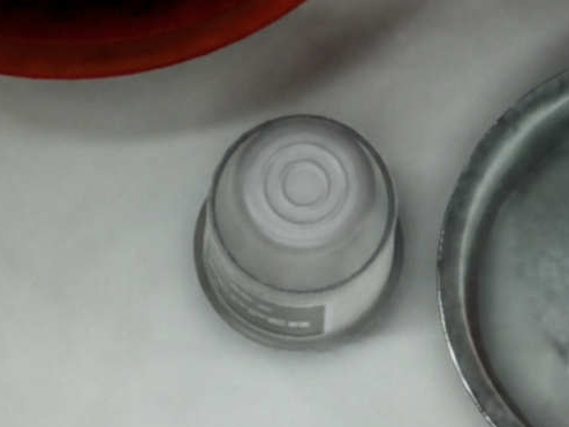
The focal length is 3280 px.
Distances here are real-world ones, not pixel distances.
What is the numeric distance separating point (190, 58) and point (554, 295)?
0.104m

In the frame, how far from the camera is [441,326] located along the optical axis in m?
0.719

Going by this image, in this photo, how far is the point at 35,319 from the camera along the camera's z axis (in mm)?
718

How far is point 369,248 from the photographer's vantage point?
2.180 feet

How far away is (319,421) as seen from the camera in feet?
2.344

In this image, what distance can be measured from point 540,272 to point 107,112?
0.102 meters

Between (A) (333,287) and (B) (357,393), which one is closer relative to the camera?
(A) (333,287)

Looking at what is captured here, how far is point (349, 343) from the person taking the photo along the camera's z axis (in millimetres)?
718

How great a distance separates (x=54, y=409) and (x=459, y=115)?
110 millimetres

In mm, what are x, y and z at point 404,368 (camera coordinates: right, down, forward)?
(26, 34, 717)

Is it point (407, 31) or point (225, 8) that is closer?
point (225, 8)

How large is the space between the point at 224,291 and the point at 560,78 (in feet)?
0.279

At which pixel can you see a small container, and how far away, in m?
(288, 249), 0.650 m

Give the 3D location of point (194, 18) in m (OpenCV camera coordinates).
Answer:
(-0.019, -0.040, 0.676)

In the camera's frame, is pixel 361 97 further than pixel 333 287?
Yes

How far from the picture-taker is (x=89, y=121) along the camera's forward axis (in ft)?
2.384

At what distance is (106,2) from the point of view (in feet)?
2.359

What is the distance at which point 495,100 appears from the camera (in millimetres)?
728
